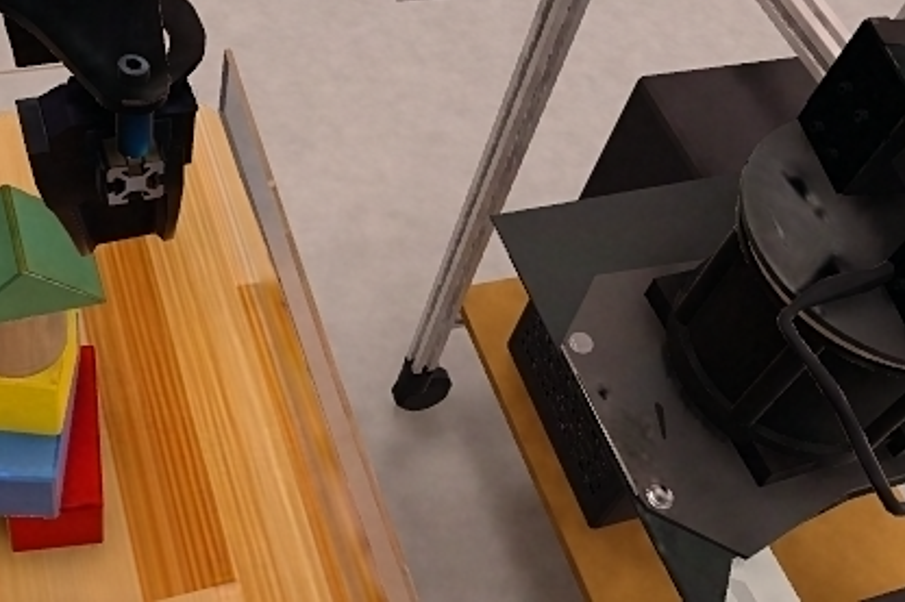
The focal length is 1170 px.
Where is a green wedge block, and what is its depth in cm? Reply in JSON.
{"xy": [11, 227], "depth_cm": 29.7}
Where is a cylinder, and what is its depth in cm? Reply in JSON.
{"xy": [29, 350], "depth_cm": 31.7}
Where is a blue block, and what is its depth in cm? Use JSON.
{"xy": [5, 463], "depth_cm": 34.3}
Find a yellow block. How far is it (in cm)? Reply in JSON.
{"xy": [22, 409], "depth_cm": 33.7}
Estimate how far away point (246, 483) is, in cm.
41.4
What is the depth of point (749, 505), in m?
0.41
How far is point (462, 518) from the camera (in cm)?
100.6
